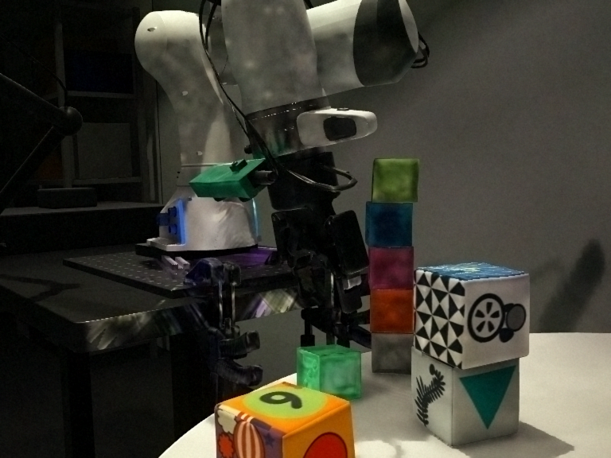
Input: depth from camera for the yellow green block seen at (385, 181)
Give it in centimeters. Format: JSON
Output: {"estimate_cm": 74}
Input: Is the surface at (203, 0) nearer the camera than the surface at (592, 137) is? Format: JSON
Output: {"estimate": true}
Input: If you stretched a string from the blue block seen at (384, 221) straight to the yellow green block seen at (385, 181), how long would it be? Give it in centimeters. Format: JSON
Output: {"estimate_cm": 5}
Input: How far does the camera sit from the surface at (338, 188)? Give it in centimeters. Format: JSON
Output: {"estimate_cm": 55}
